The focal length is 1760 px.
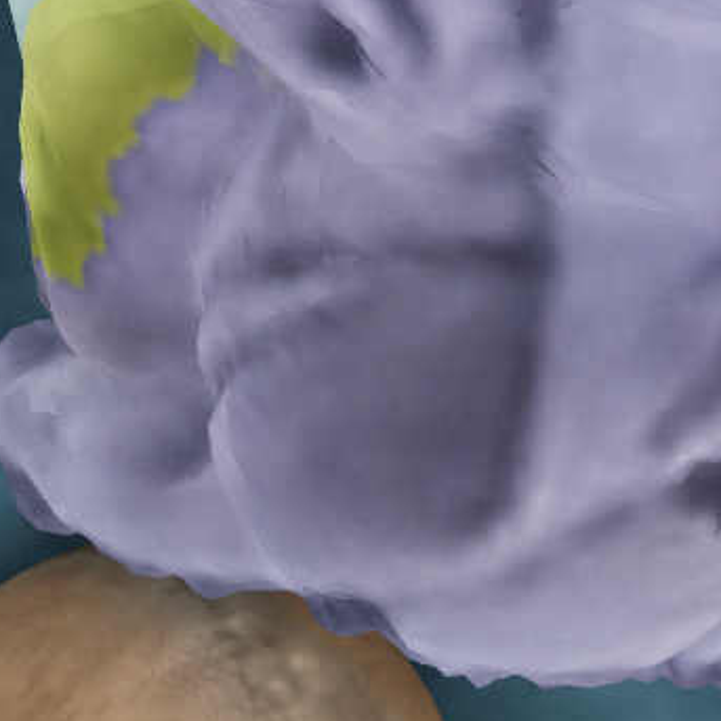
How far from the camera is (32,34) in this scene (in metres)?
0.198

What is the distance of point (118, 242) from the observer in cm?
21.2

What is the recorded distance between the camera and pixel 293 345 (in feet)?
0.617

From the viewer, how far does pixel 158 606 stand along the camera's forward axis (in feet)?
1.103

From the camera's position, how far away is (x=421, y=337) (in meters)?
0.180

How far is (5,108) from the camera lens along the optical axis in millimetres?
365

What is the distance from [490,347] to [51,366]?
3.99 inches

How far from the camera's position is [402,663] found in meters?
0.359

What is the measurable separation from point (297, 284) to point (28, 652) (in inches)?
6.70

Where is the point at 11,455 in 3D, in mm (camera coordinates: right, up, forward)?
(-52, -14, 265)

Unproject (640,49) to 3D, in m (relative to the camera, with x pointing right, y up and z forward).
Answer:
(0.024, 0.027, 0.151)

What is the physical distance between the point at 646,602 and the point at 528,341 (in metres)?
0.041

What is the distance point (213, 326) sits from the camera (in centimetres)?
19.8

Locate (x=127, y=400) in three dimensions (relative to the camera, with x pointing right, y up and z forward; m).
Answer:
(-0.032, -0.005, 0.248)

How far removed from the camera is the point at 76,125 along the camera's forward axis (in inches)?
7.85
